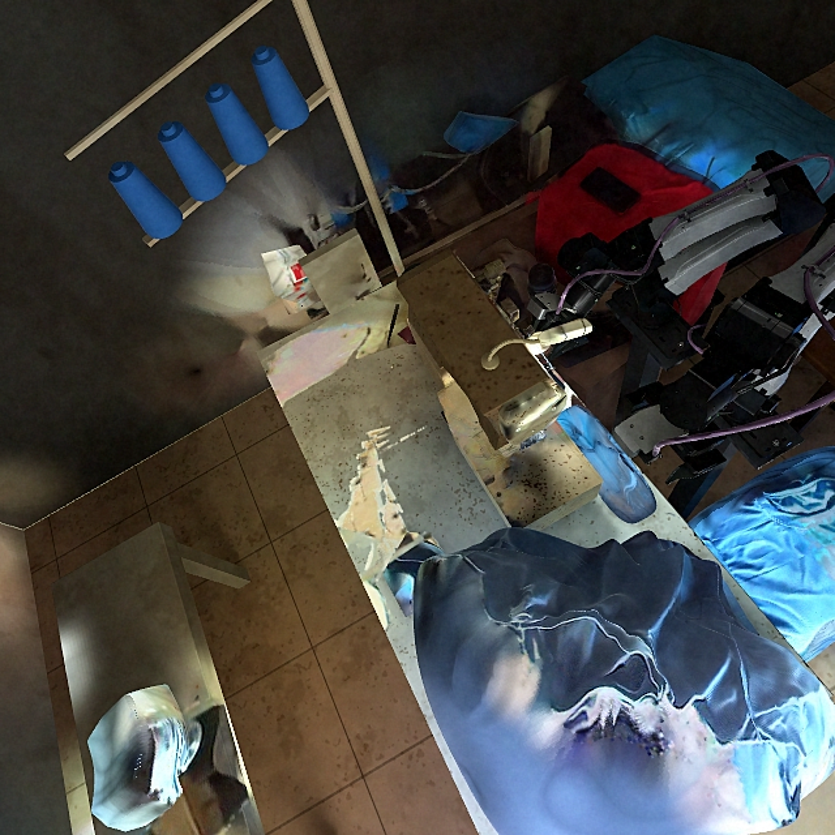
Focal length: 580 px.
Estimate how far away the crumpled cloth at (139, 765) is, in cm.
117.3
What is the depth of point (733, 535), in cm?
126.4
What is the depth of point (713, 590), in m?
0.93
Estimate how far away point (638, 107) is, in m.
1.68
